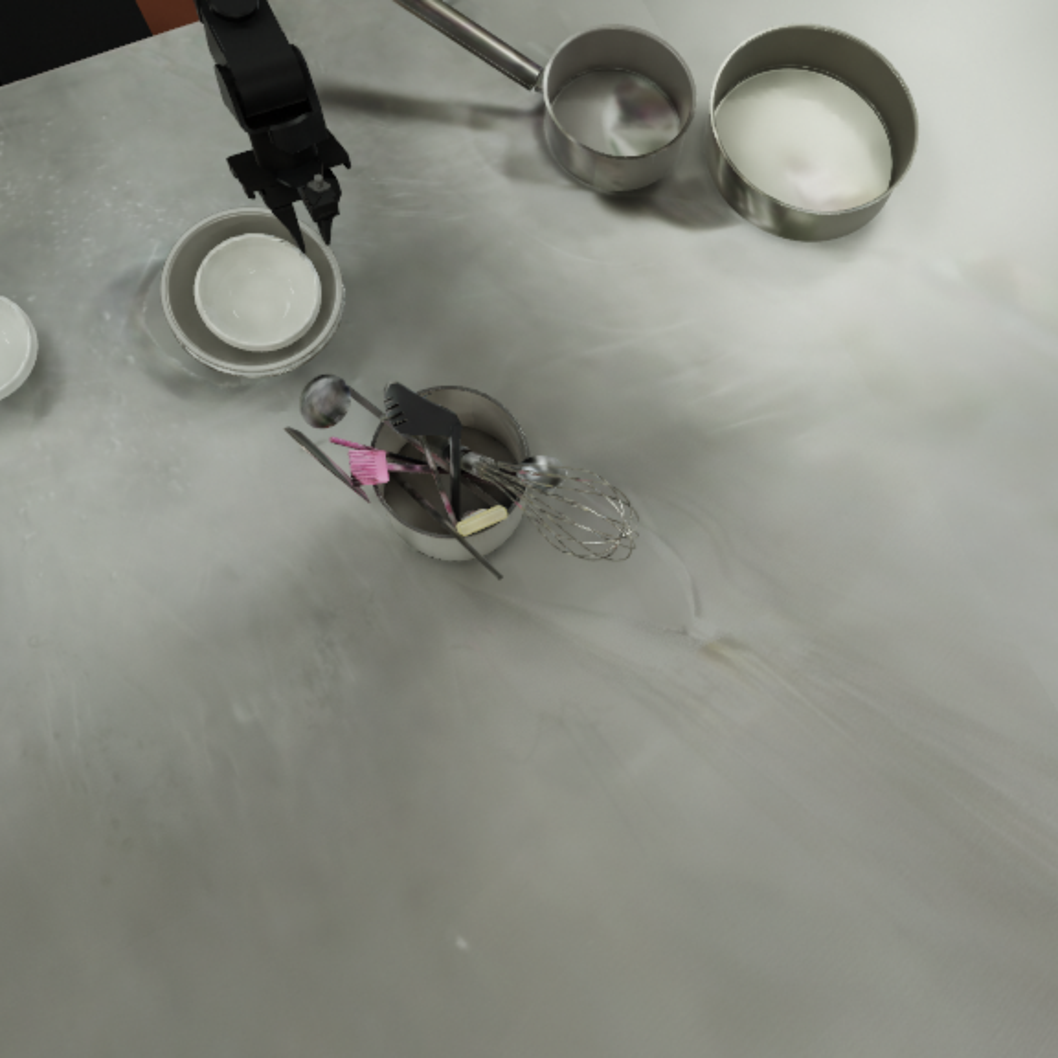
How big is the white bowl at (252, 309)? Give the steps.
Actual span ≈ 12.2 cm
Edge pixels: (195, 292), (320, 292)
Span in pixels = 320 − 195 = 125 px
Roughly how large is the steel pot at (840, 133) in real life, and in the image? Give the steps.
Actual span ≈ 26.0 cm
Edge pixels: (759, 229), (855, 36)
Span in pixels = √((855 − 759)² + (229 − 36)²) = 216 px
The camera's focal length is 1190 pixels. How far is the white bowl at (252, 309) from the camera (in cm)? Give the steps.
Distance from the camera = focal length × actual span ÷ span in pixels = 1190 × 12.2 ÷ 125 = 116.1 cm
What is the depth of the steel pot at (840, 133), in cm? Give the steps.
Distance from the camera = focal length × actual span ÷ span in pixels = 1190 × 26.0 ÷ 216 = 143.2 cm
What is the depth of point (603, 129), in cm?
139.3
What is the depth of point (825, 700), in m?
1.26
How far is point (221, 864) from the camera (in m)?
1.13
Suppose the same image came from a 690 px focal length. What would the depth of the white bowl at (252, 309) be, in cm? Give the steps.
Distance from the camera = focal length × actual span ÷ span in pixels = 690 × 12.2 ÷ 125 = 67.3 cm
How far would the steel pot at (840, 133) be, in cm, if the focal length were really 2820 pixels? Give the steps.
Distance from the camera = focal length × actual span ÷ span in pixels = 2820 × 26.0 ÷ 216 = 339.4 cm
